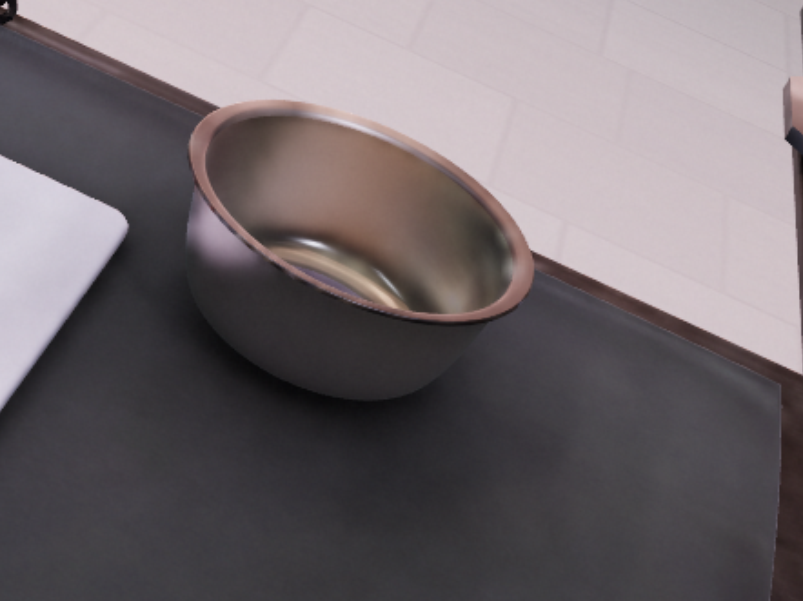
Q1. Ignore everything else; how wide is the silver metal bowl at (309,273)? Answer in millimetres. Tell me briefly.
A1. Just about 100 millimeters.

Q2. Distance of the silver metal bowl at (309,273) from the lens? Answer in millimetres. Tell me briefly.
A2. It's about 651 millimeters away.

